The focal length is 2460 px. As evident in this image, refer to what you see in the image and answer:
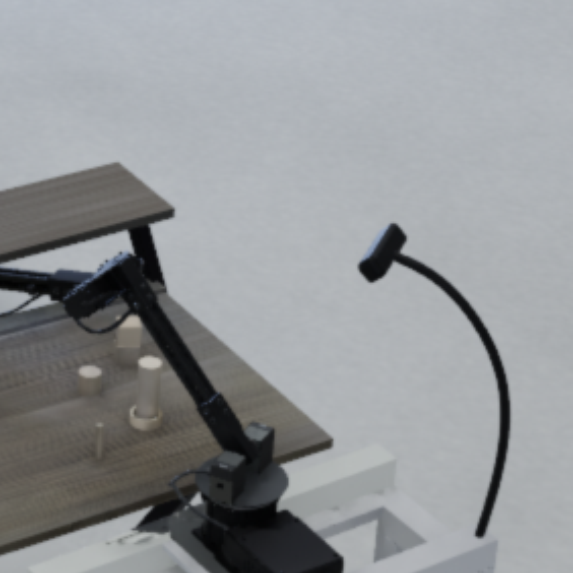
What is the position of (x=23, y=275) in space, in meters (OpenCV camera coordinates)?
(-0.307, -0.013, 2.868)

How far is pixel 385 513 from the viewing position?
3053 millimetres

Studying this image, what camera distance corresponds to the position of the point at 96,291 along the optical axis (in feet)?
9.12

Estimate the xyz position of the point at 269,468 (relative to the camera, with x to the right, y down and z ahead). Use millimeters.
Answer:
(-20, 213, 2879)

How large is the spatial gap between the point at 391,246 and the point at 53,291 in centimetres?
39.3

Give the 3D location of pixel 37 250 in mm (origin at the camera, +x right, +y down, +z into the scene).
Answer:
(-322, -46, 3191)

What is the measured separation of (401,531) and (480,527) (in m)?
0.14

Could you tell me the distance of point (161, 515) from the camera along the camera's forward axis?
136.38 inches

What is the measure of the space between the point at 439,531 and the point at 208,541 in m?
0.32

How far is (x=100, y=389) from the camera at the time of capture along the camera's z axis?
313.7 cm

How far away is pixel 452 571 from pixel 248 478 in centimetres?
27.1

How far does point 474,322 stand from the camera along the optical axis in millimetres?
2798

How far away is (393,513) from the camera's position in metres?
3.04

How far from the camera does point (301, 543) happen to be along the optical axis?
281.0 cm

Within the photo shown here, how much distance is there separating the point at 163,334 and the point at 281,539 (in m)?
0.27

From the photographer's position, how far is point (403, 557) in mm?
2891

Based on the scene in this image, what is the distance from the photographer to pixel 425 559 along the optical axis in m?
2.89

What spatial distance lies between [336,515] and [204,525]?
21.7 centimetres
